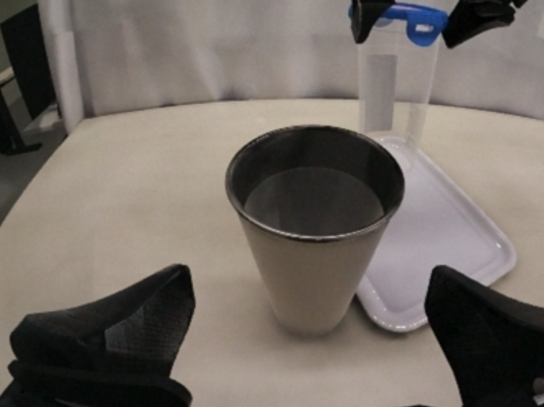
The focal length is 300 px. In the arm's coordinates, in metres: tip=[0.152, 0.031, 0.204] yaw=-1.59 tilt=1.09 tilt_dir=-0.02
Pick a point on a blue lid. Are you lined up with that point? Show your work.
Blue lid: pixel (440, 19)
Spot straight below the gripper: (306, 369)
Error right in the image ≈ 0.108 m
Error up in the image ≈ 0.183 m
Image right, in the arm's axes = (cos(yaw), sin(yaw)) = (cos(-1.59), sin(-1.59)) = (-0.019, -1.000)
Image up, in the arm's axes = (-sin(yaw), cos(yaw)) = (1.000, -0.019)
Move = error right × image right + error up × image up = 0.108 × (-0.019, -1.000) + 0.183 × (1.000, -0.019) = (0.181, -0.111) m
Goal = tip + move = (0.152, 0.031) + (0.181, -0.111) = (0.333, -0.080) m
Distance to move = √(0.181² + (-0.111)²) = 0.212 m
Lined up (within 0.02 m)? 0.212 ≥ 0.02, so no
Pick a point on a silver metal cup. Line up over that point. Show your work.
Silver metal cup: pixel (304, 247)
Spot straight below the gripper: (306, 369)
Error right in the image ≈ -0.003 m
Error up in the image ≈ 0.017 m
Image right, in the arm's axes = (cos(yaw), sin(yaw)) = (cos(-1.59), sin(-1.59)) = (-0.019, -1.000)
Image up, in the arm's axes = (-sin(yaw), cos(yaw)) = (1.000, -0.019)
Move = error right × image right + error up × image up = -0.003 × (-0.019, -1.000) + 0.017 × (1.000, -0.019) = (0.017, 0.003) m
Goal = tip + move = (0.152, 0.031) + (0.017, 0.003) = (0.169, 0.034) m
Distance to move = √(0.017² + 0.003²) = 0.017 m
Lined up before the move (within 0.02 m)? 0.017 < 0.02, so yes
